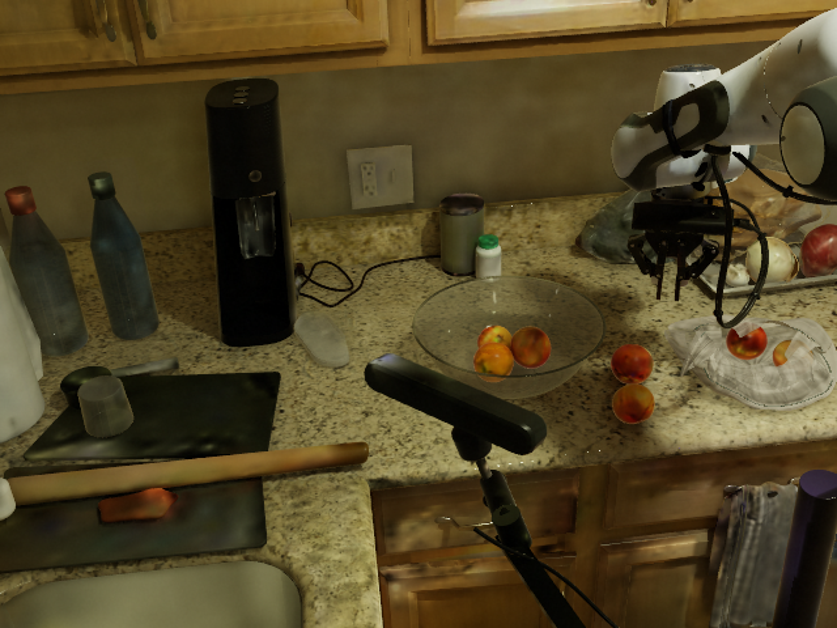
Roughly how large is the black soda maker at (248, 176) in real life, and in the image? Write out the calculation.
True size ≈ 44.5 cm
Edge pixels: (242, 78), (259, 345)
Size in pixels = sqrt((259 - 242)^2 + (345 - 78)^2) = 268 px
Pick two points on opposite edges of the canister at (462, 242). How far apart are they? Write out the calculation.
True size ≈ 16.1 cm
Edge pixels: (462, 193), (462, 277)
Size in pixels = 277 - 193 = 84 px
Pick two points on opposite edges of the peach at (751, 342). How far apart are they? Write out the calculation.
True size ≈ 6.3 cm
Edge pixels: (726, 344), (767, 342)
Size in pixels = sqrt((767 - 726)^2 + (344 - 342)^2) = 41 px
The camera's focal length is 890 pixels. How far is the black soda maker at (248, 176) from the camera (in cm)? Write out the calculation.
Distance from the camera = focal length * true size / size in pixels = 890 * 44.5 / 268 = 147.8 cm
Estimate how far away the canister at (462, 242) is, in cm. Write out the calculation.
Distance from the camera = focal length * true size / size in pixels = 890 * 16.1 / 84 = 170.6 cm
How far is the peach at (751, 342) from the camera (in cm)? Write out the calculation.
Distance from the camera = focal length * true size / size in pixels = 890 * 6.3 / 41 = 136.8 cm
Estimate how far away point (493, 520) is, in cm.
75.6
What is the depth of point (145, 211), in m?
1.695
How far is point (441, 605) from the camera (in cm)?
143.5
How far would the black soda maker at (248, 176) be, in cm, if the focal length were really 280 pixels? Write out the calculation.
Distance from the camera = focal length * true size / size in pixels = 280 * 44.5 / 268 = 46.5 cm
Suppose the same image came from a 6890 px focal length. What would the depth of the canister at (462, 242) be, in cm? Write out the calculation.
Distance from the camera = focal length * true size / size in pixels = 6890 * 16.1 / 84 = 1320.6 cm
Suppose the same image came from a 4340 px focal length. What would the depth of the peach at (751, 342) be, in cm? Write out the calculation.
Distance from the camera = focal length * true size / size in pixels = 4340 * 6.3 / 41 = 666.9 cm
